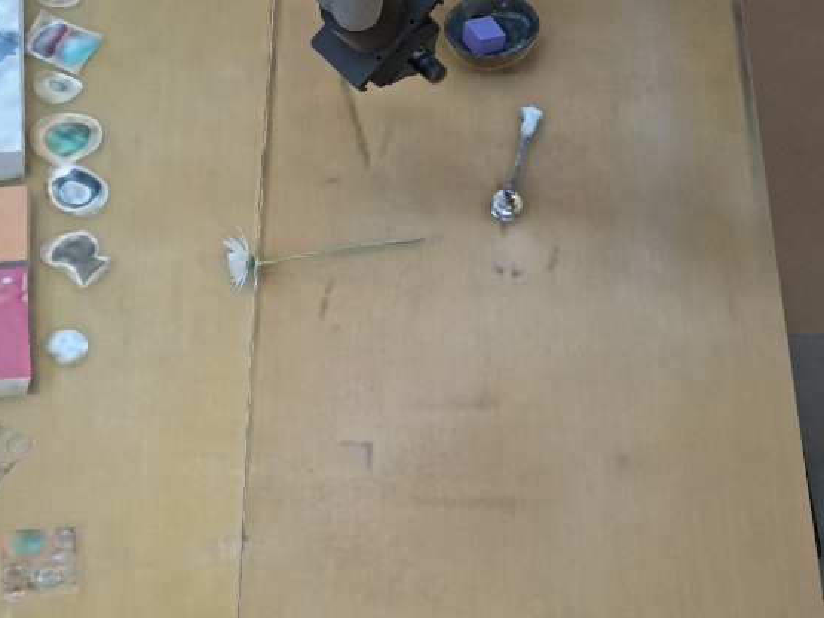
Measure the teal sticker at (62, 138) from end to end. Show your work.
Actual size ≈ 6.6 cm
Opposite edges: (30, 138), (102, 138)
Size in the image = 102 − 30 = 72 px
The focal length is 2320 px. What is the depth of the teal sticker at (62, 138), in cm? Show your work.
Distance = focal length × actual size ÷ size in the image = 2320 × 6.6 ÷ 72 = 212.7 cm
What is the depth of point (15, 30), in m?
2.165
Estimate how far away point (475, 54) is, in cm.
214.2
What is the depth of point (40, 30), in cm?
221.0
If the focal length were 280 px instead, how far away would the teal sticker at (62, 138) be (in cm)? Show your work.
Distance = focal length × actual size ÷ size in the image = 280 × 6.6 ÷ 72 = 25.7 cm
